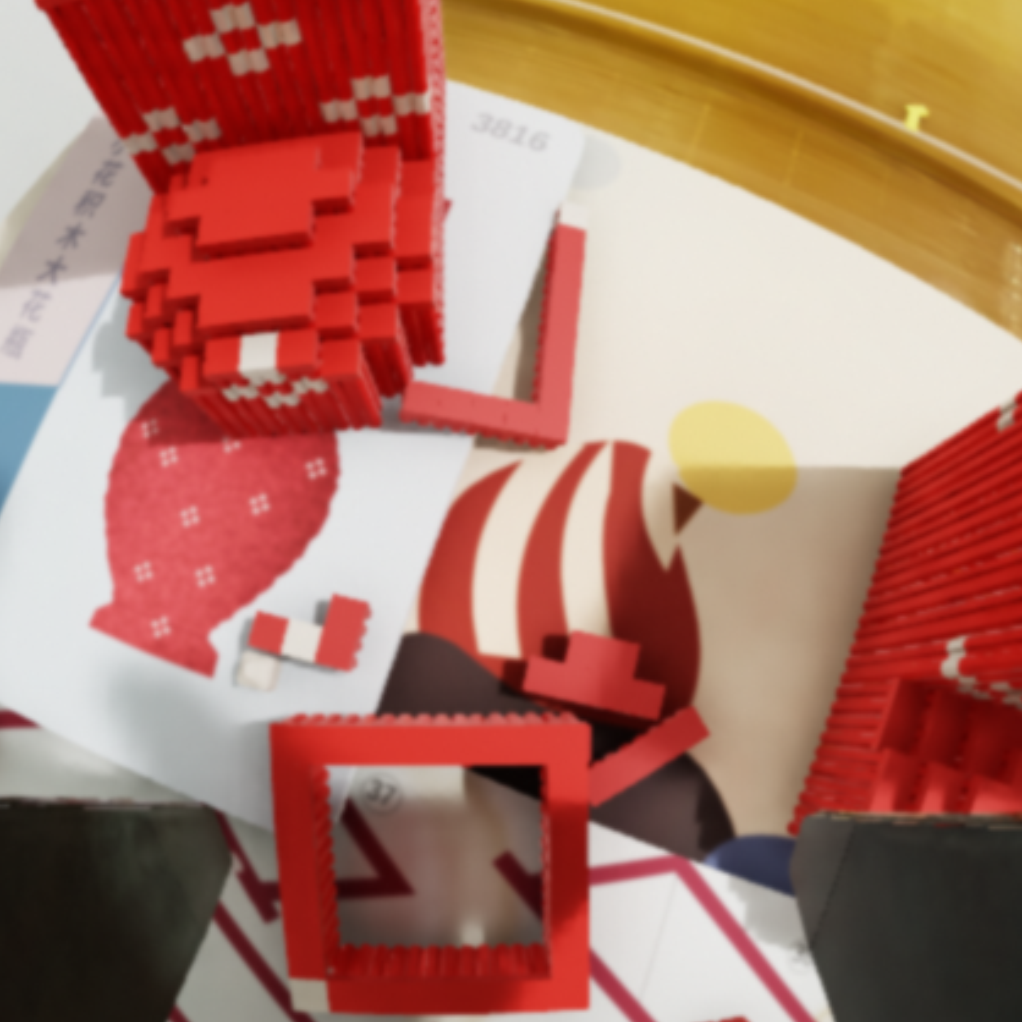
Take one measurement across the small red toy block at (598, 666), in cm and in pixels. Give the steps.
Physical span ≈ 1.4 cm
Opposite edges: (589, 706), (606, 635)
Span in pixels = √((606 − 589)² + (706 − 635)²) = 73 px
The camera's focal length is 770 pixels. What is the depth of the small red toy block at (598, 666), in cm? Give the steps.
Depth = focal length × physical span ÷ span in pixels = 770 × 1.4 ÷ 73 = 14.8 cm
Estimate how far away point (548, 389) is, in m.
0.159
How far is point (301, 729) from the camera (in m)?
0.124
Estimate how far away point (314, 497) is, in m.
0.154
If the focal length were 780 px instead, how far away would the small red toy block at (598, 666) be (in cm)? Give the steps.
Depth = focal length × physical span ÷ span in pixels = 780 × 1.4 ÷ 73 = 15.0 cm
